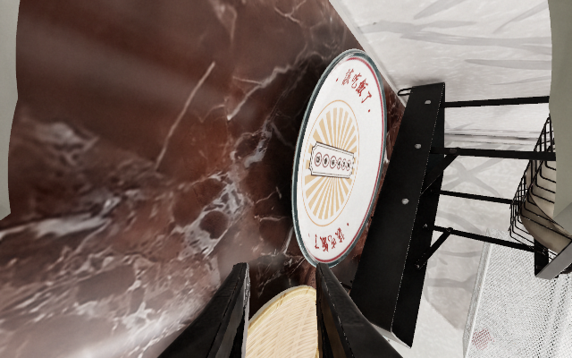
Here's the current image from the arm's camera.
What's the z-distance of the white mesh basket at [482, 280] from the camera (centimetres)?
Around 61 centimetres.
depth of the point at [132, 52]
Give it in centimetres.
Roughly 9 centimetres from the viewpoint.
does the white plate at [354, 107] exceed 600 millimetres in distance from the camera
nope
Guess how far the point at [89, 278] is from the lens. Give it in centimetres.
Somewhere near 10 centimetres.
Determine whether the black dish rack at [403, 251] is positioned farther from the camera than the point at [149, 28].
yep
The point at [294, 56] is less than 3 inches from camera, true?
nope
